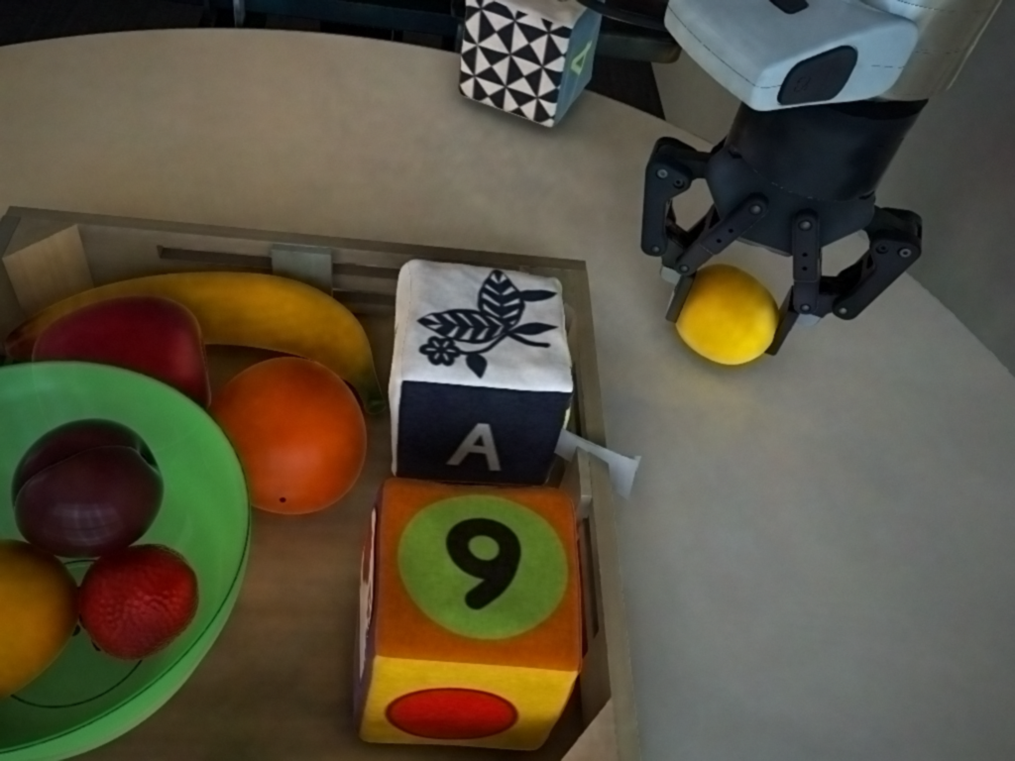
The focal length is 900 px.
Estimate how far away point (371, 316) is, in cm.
51.0
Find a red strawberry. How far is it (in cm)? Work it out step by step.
Location: (148, 595)
Edge pixels: (80, 622), (198, 580)
Apparent size = √((198 - 80)² + (622 - 580)²) = 125 px
Physical size ≈ 4.6 cm
Depth = focal length · physical size / apparent size = 900 · 4.6 / 125 = 33.1 cm
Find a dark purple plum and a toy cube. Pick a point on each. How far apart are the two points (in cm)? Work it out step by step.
Dark purple plum: at (92, 509), depth ≈ 33.3 cm
Toy cube: at (508, 400), depth ≈ 39.3 cm
Difference across the image ≈ 15.9 cm
Depth difference = 39.3 - 33.3 = 6.0 cm
Distance = √(difference across the image² + depth difference²) = √(15.9² + 6.0²) = 17.0 cm
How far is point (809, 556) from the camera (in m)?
0.458
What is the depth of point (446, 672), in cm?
31.2
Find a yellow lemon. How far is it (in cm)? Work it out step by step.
Location: (730, 322)
Edge pixels: (712, 360), (748, 272)
Apparent size = √((748 - 712)² + (360 - 272)²) = 95 px
Physical size ≈ 5.4 cm
Depth = focal length · physical size / apparent size = 900 · 5.4 / 95 = 51.2 cm
